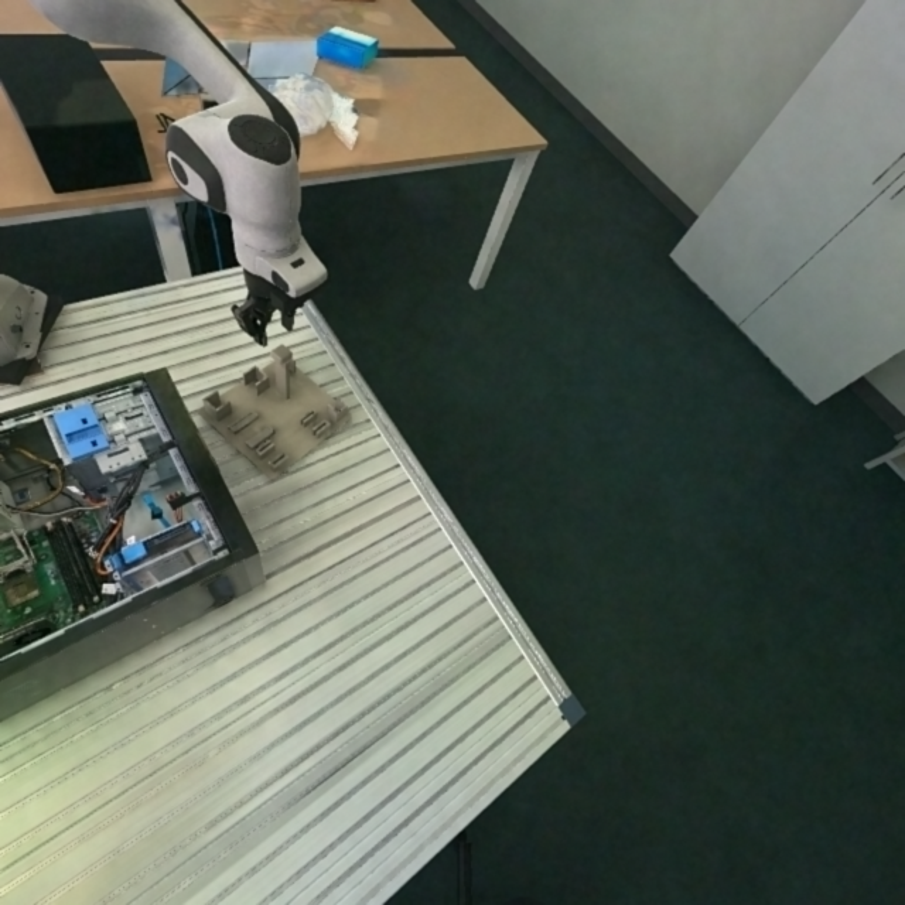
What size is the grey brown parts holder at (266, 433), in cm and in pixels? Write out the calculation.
Physical size ≈ 21.5 cm
Opposite edges: (231, 444), (312, 380)
Size in the image = √((312 - 231)² + (444 - 380)²) = 103 px
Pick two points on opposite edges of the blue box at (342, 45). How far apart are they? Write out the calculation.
Physical size ≈ 22.6 cm
Opposite edges: (316, 38), (375, 55)
Size in the image = √((375 - 316)² + (55 - 38)²) = 61 px
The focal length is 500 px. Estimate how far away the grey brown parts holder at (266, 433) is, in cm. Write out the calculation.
Depth = focal length · physical size / size in the image = 500 · 21.5 / 103 = 104.4 cm
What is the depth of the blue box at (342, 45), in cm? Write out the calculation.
Depth = focal length · physical size / size in the image = 500 · 22.6 / 61 = 185.2 cm
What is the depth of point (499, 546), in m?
1.891
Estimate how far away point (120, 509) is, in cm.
78.4
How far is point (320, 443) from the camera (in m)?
1.016
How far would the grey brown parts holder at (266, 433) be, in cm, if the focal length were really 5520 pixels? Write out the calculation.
Depth = focal length · physical size / size in the image = 5520 · 21.5 / 103 = 1152.2 cm
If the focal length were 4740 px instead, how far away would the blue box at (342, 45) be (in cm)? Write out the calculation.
Depth = focal length · physical size / size in the image = 4740 · 22.6 / 61 = 1756.1 cm
